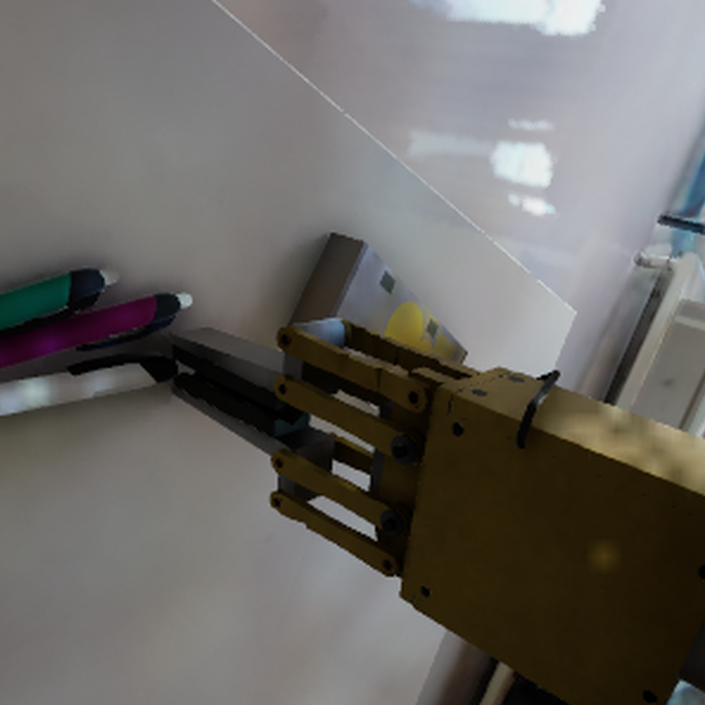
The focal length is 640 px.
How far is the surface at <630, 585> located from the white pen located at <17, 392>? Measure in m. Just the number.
0.219

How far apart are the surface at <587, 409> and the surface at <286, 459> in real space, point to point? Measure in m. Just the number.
0.119

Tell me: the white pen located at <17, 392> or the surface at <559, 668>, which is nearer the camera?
surface at <559, 668>

